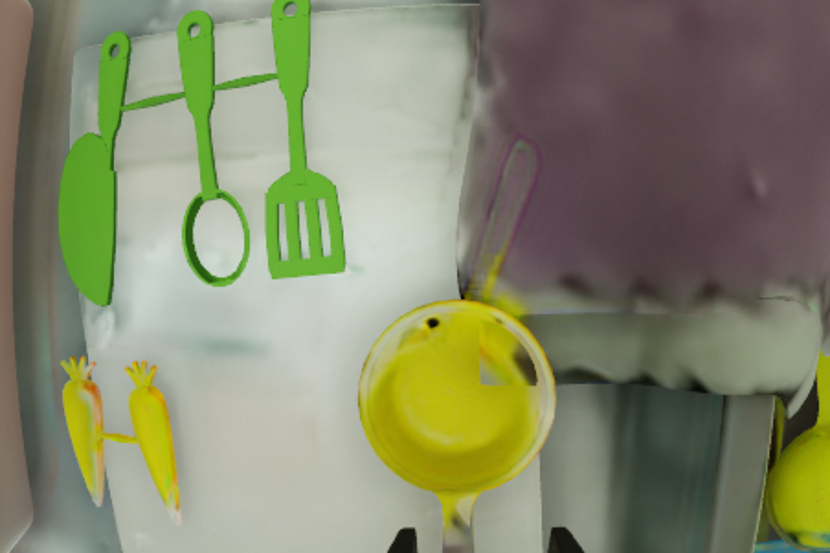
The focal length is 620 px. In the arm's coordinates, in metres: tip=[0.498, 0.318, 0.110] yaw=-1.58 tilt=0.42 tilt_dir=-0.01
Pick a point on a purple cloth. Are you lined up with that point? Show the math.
Purple cloth: at (616, 217)
Spot straight below the gripper: (478, 492)
Error right in the picture ≈ 0.029 m
Error up in the picture ≈ 0.070 m
Picture right, in the arm's axes = (cos(yaw), sin(yaw)) = (cos(-1.58), sin(-1.58)) = (-0.009, -1.000)
Picture up, in the arm's axes = (-sin(yaw), cos(yaw)) = (1.000, -0.009)
Move = error right × picture right + error up × picture up = 0.029 × (-0.009, -1.000) + 0.070 × (1.000, -0.009) = (0.070, -0.030) m
New position = tip + move = (0.498, 0.318) + (0.070, -0.030) = (0.568, 0.288) m
Length of the move = √(0.070² + (-0.030)²) = 0.076 m
Lined up (within 0.02 m)? 0.076 ≥ 0.02, so no
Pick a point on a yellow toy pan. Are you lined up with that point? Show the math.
Yellow toy pan: at (483, 440)
Spot straight below the gripper: (478, 492)
Error right in the picture ≈ 0.001 m
Error up in the picture ≈ 0.015 m
Picture right, in the arm's axes = (cos(yaw), sin(yaw)) = (cos(-1.58), sin(-1.58)) = (-0.009, -1.000)
Picture up, in the arm's axes = (-sin(yaw), cos(yaw)) = (1.000, -0.009)
Move = error right × picture right + error up × picture up = 0.001 × (-0.009, -1.000) + 0.015 × (1.000, -0.009) = (0.015, -0.001) m
New position = tip + move = (0.498, 0.318) + (0.015, -0.001) = (0.513, 0.317) m
Length of the move = √(0.015² + (-0.001)²) = 0.015 m
Lined up (within 0.02 m)? 0.015 < 0.02, so yes
